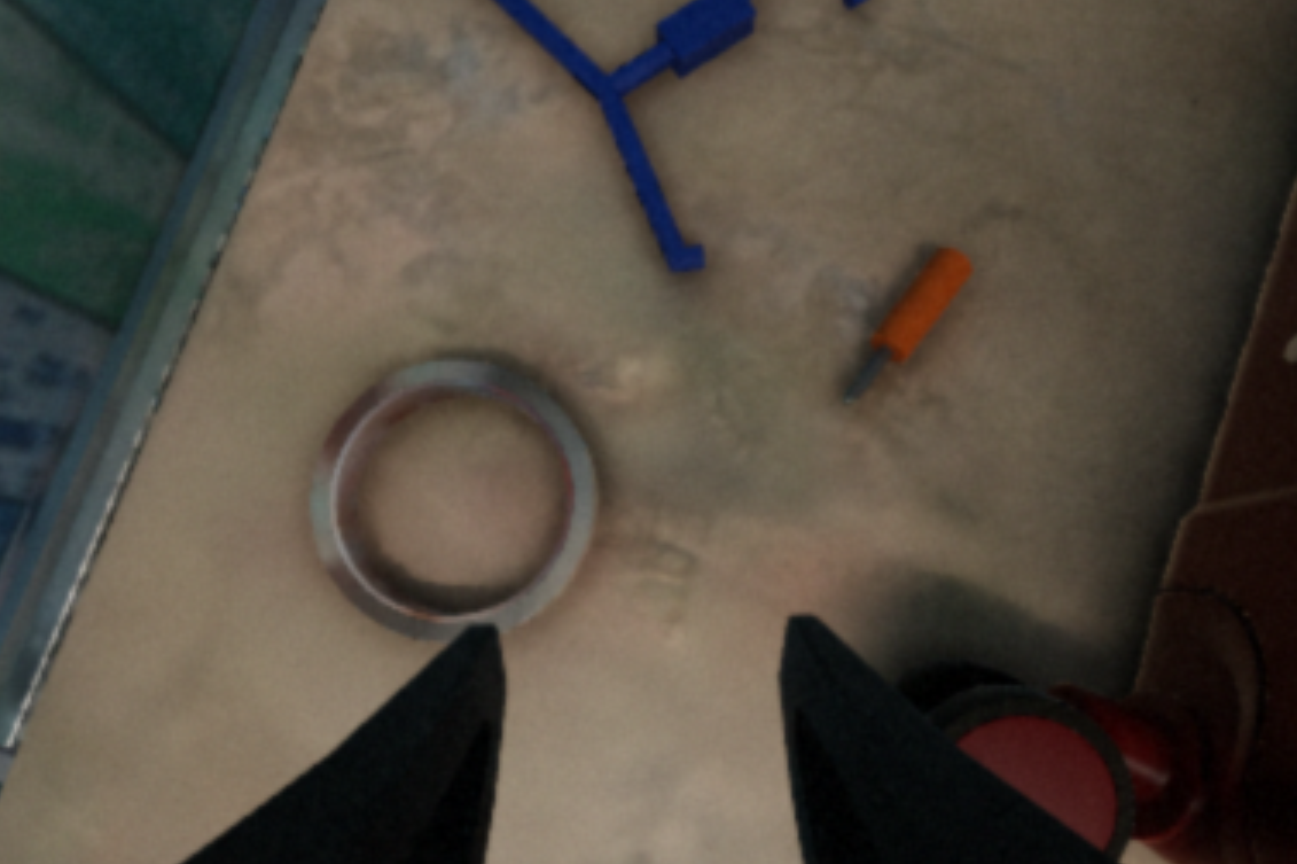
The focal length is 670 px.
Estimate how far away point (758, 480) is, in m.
0.228
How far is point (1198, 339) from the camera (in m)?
0.228
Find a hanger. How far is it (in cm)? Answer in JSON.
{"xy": [682, 49], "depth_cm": 23.2}
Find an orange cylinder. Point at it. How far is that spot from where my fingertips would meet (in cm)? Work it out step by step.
Where the fingertips would meet: at (643, 651), depth ~ 10.1 cm
Orange cylinder: at (889, 339), depth ~ 21.7 cm
Ahead = object depth - fingertip depth = 21.7 - 10.1 = 11.6 cm
Right of the fingertips ~ 7.9 cm
Down from the fingertips ~ -7.9 cm
Distance = sqrt(ahead**2 + right**2 + down**2) = sqrt(11.6**2 + 7.9**2 + (-7.9)**2) = 16.1 cm
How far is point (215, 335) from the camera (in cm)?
23.9
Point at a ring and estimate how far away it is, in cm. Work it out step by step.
Pixel: (452, 380)
Edge pixels: (310, 502), (598, 502)
Span in the image = 598 - 310 = 288 px
Real span ~ 9.4 cm
Depth = focal length * real span / span in the image = 670 * 9.4 / 288 = 21.9 cm
